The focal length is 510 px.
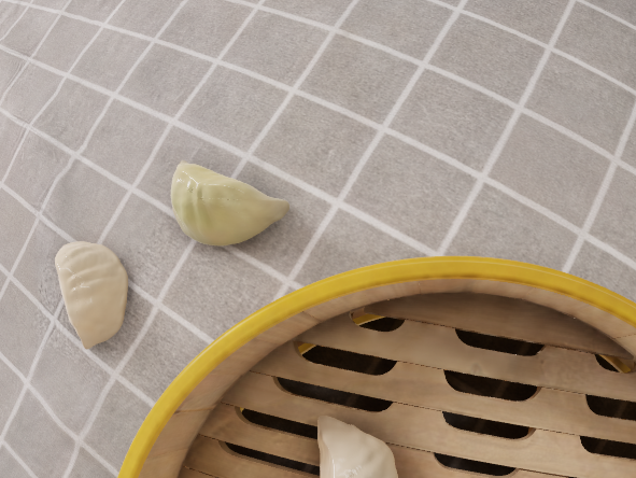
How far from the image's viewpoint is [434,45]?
22.4 cm

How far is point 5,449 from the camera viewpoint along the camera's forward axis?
219 millimetres

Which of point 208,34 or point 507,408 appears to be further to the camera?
point 208,34

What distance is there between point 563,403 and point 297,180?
13.9 cm

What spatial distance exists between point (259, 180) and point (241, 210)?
0.089 feet

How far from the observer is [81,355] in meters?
0.217

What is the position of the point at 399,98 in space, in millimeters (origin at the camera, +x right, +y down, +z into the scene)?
(36, -63, 221)

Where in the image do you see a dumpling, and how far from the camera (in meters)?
(94, 264), 0.217 meters

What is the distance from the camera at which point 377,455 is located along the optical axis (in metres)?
0.144

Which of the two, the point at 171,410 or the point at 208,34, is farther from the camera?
the point at 208,34

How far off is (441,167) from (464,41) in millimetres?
66

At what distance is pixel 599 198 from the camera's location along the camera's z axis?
0.190 m

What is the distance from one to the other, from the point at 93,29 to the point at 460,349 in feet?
0.916

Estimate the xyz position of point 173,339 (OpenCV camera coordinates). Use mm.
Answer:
(-63, 43, 214)

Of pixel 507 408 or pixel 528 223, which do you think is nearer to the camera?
pixel 507 408

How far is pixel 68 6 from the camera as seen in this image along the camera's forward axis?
0.293 metres

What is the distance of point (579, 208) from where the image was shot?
190 mm

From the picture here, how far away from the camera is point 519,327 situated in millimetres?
158
